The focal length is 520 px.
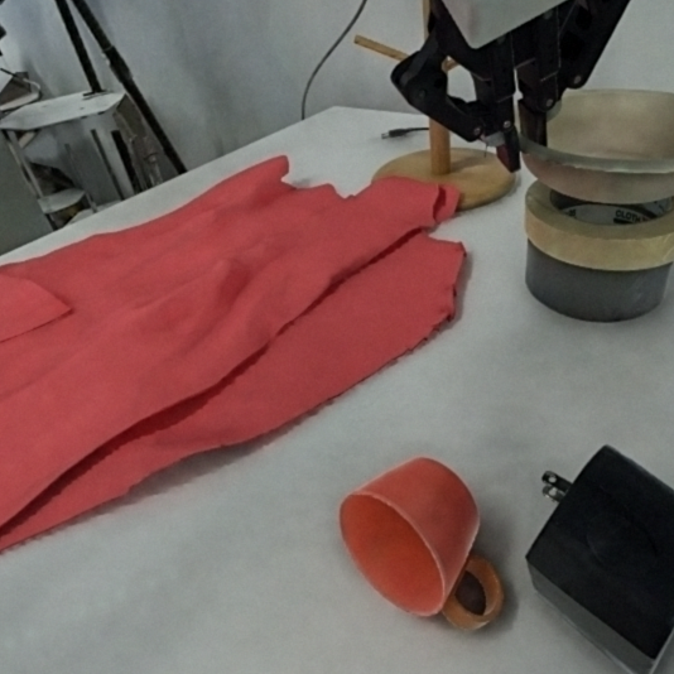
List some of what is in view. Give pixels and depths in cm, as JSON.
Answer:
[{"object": "red cloth", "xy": [67, 328], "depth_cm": 45.3}, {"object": "cream bowl", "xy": [605, 145], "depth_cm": 37.6}, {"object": "orange cup", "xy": [410, 539], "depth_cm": 26.8}, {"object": "cream tape roll", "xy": [566, 231], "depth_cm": 32.8}, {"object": "black plug adapter", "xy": [596, 576], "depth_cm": 19.4}]

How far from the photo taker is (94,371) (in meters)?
0.39

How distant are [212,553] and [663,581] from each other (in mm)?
203

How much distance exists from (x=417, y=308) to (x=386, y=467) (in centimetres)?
14.0

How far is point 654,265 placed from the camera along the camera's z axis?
0.32 m

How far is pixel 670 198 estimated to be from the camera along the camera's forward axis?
33.7cm

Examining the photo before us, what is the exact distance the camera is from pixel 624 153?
0.37m

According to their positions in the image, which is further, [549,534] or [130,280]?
[130,280]

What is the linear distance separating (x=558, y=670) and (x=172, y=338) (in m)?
0.31

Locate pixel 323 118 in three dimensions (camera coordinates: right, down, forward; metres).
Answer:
(-0.018, -0.376, 0.850)

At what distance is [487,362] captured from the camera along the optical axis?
352mm

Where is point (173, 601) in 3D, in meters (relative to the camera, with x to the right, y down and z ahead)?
(-0.075, 0.122, 0.269)

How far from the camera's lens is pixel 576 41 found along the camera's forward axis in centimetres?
27.5

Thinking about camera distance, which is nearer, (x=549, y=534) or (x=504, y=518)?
(x=549, y=534)

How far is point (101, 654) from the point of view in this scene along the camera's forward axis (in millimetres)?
257

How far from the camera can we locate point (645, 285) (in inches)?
13.45

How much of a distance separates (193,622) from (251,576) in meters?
0.03

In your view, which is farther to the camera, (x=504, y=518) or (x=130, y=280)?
(x=130, y=280)
